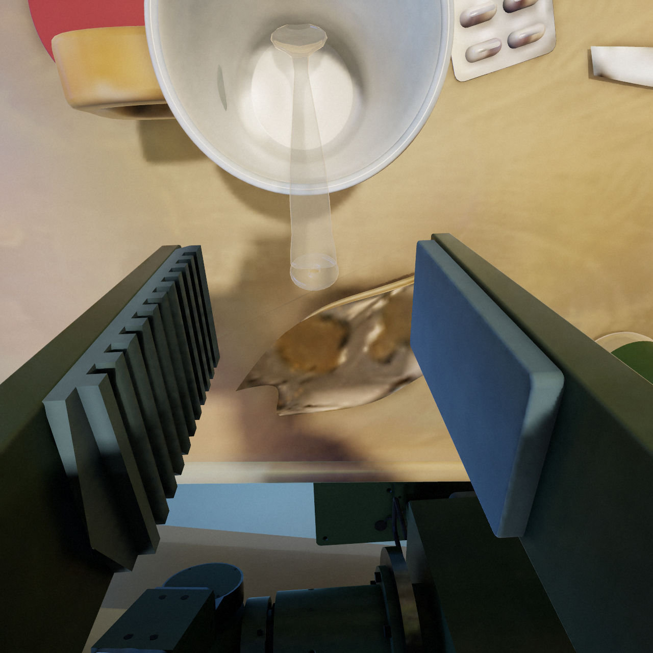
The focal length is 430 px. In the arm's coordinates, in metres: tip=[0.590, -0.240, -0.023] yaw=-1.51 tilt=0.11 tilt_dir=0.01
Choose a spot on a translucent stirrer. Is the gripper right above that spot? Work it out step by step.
Translucent stirrer: at (306, 234)
Where the gripper would land: (308, 268)
Offset right in the image: about 0.000 m
Offset up in the image: about 0.007 m
Image right, in the arm's axes = (cos(yaw), sin(yaw)) = (cos(-1.51), sin(-1.51)) = (0.061, -0.998)
Image up, in the arm's axes = (-sin(yaw), cos(yaw)) = (0.998, 0.061)
Move = offset right * image right + offset up * image up = 0.000 * (0.061, -0.998) + 0.007 * (0.998, 0.061) = (0.007, 0.000) m
New position = tip + move = (0.590, -0.240) + (0.007, 0.000) = (0.597, -0.240) m
Distance to move = sqrt(0.007^2 + 0.000^2) = 0.007 m
Lined up (within 0.02 m)? 0.007 < 0.02, so yes
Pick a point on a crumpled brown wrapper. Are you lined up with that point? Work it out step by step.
Crumpled brown wrapper: at (301, 364)
Where the gripper would land: (308, 268)
Offset right in the image: about -0.008 m
Offset up in the image: about -0.091 m
Image right, in the arm's axes = (cos(yaw), sin(yaw)) = (cos(-1.51), sin(-1.51)) = (0.061, -0.998)
Image up, in the arm's axes = (-sin(yaw), cos(yaw)) = (0.998, 0.061)
Move = offset right * image right + offset up * image up = -0.008 * (0.061, -0.998) + (-0.091) * (0.998, 0.061) = (-0.091, 0.002) m
New position = tip + move = (0.590, -0.240) + (-0.091, 0.002) = (0.499, -0.238) m
Distance to move = sqrt((-0.091)^2 + 0.002^2) = 0.091 m
Lined up (within 0.02 m)? 0.091 >= 0.02, so no
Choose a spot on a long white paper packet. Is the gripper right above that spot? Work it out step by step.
Long white paper packet: at (639, 58)
Where the gripper would land: (308, 268)
Offset right in the image: about 0.192 m
Offset up in the image: about 0.072 m
Image right, in the arm's axes = (cos(yaw), sin(yaw)) = (cos(-1.51), sin(-1.51)) = (0.061, -0.998)
Image up, in the arm's axes = (-sin(yaw), cos(yaw)) = (0.998, 0.061)
Move = offset right * image right + offset up * image up = 0.192 * (0.061, -0.998) + 0.072 * (0.998, 0.061) = (0.084, -0.187) m
New position = tip + move = (0.590, -0.240) + (0.084, -0.187) = (0.674, -0.427) m
Distance to move = sqrt(0.084^2 + (-0.187)^2) = 0.205 m
Lined up (within 0.02 m)? 0.205 >= 0.02, so no
